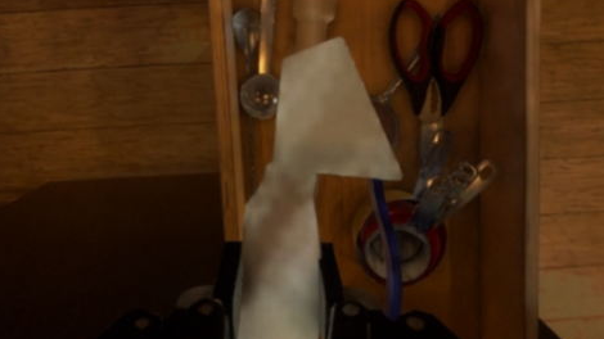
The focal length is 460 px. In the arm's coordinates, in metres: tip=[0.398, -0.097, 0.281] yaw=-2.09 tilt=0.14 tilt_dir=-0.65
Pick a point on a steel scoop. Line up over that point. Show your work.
Steel scoop: at (258, 93)
Going straight down, the gripper lands at: (276, 140)
Gap right in the picture ≈ -0.017 m
Gap up in the picture ≈ 0.049 m
Picture right, in the arm's axes = (cos(yaw), sin(yaw)) = (cos(-2.09), sin(-2.09)) = (-0.496, -0.868)
Picture up, in the arm's axes = (-sin(yaw), cos(yaw)) = (0.868, -0.496)
Move = gap right × picture right + gap up × picture up = -0.017 × (-0.496, -0.868) + 0.049 × (0.868, -0.496) = (0.051, -0.010) m
Goal = tip + move = (0.398, -0.097) + (0.051, -0.010) = (0.449, -0.107) m
Distance to move = √(0.051² + (-0.010)²) = 0.052 m
Lined up to begin with (within 0.02 m)? 0.052 ≥ 0.02, so no
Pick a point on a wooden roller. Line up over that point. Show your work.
Wooden roller: at (307, 17)
Going straight down, the gripper lands at: (276, 140)
Gap right in the picture ≈ 0.029 m
Gap up in the picture ≈ 0.120 m
Picture right, in the arm's axes = (cos(yaw), sin(yaw)) = (cos(-2.09), sin(-2.09)) = (-0.496, -0.868)
Picture up, in the arm's axes = (-sin(yaw), cos(yaw)) = (0.868, -0.496)
Move = gap right × picture right + gap up × picture up = 0.029 × (-0.496, -0.868) + 0.120 × (0.868, -0.496) = (0.090, -0.085) m
Goal = tip + move = (0.398, -0.097) + (0.090, -0.085) = (0.488, -0.182) m
Distance to move = √(0.090² + (-0.085)²) = 0.124 m
Lined up to begin with (within 0.02 m)? 0.124 ≥ 0.02, so no
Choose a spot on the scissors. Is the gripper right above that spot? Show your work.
Scissors: at (424, 77)
Going straight down, the gripper lands at: (276, 140)
Gap right in the picture ≈ 0.144 m
Gap up in the picture ≈ 0.065 m
Picture right, in the arm's axes = (cos(yaw), sin(yaw)) = (cos(-2.09), sin(-2.09)) = (-0.496, -0.868)
Picture up, in the arm's axes = (-sin(yaw), cos(yaw)) = (0.868, -0.496)
Move = gap right × picture right + gap up × picture up = 0.144 × (-0.496, -0.868) + 0.065 × (0.868, -0.496) = (-0.015, -0.157) m
Goal = tip + move = (0.398, -0.097) + (-0.015, -0.157) = (0.383, -0.254) m
Distance to move = √((-0.015)² + (-0.157)²) = 0.158 m
Lined up (within 0.02 m)? 0.158 ≥ 0.02, so no
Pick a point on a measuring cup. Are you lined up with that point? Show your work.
Measuring cup: at (435, 197)
Going straight down, the gripper lands at: (276, 140)
Gap right in the picture ≈ 0.139 m
Gap up in the picture ≈ -0.038 m
Picture right, in the arm's axes = (cos(yaw), sin(yaw)) = (cos(-2.09), sin(-2.09)) = (-0.496, -0.868)
Picture up, in the arm's axes = (-sin(yaw), cos(yaw)) = (0.868, -0.496)
Move = gap right × picture right + gap up × picture up = 0.139 × (-0.496, -0.868) + (-0.038) × (0.868, -0.496) = (-0.102, -0.102) m
Goal = tip + move = (0.398, -0.097) + (-0.102, -0.102) = (0.296, -0.199) m
Distance to move = √((-0.102)² + (-0.102)²) = 0.144 m
Lined up (within 0.02 m)? 0.144 ≥ 0.02, so no
